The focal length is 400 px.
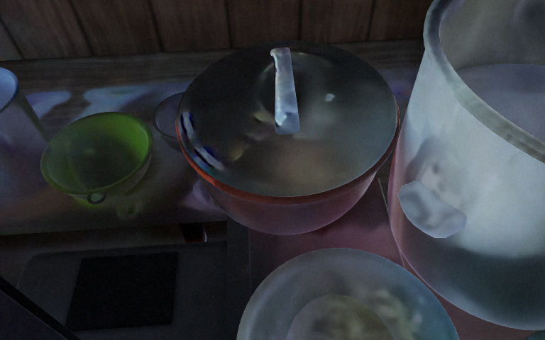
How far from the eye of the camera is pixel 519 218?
33.8 centimetres

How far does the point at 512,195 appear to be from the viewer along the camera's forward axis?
0.33m

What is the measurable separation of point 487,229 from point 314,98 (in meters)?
0.23

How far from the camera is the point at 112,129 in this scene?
2.823 feet

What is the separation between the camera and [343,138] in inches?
18.08

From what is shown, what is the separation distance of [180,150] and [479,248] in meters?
0.60

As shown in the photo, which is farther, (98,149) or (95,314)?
(98,149)

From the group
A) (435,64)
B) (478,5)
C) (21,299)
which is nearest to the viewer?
(435,64)

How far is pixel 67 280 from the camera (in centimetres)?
81.8

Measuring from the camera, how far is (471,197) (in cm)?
36.7

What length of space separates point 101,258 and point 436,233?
27.14 inches

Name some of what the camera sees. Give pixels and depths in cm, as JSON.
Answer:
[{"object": "green bowl", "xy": [79, 153], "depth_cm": 84.2}, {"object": "pot lid", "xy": [268, 106], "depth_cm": 48.2}, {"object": "cooking pot", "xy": [311, 214], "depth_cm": 48.1}]

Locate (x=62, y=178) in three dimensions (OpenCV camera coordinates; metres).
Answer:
(-0.411, 0.016, 0.789)

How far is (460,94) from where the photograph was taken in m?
0.32

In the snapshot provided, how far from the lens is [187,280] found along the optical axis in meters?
0.81

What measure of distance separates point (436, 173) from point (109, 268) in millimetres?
681

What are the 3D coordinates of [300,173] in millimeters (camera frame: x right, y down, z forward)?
(30, 3, 440)
